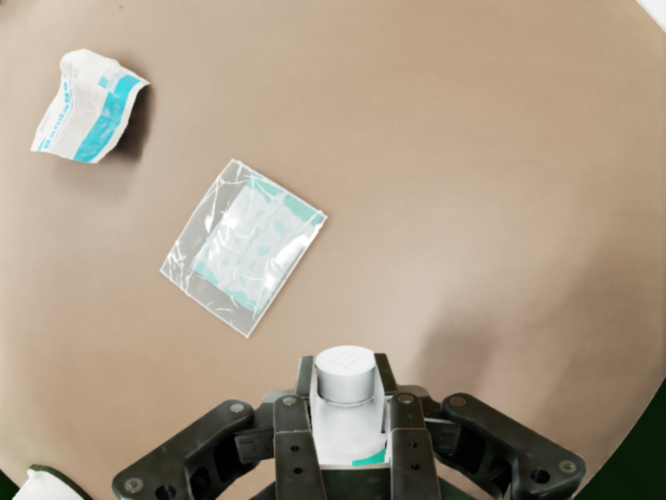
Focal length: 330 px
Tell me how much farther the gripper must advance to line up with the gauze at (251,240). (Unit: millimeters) Approx. 85 mm.
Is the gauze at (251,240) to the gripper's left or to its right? Left.
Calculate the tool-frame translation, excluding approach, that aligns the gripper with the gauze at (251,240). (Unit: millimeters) 65 mm left / 55 mm up.
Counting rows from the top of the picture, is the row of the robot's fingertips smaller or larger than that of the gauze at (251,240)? Larger.
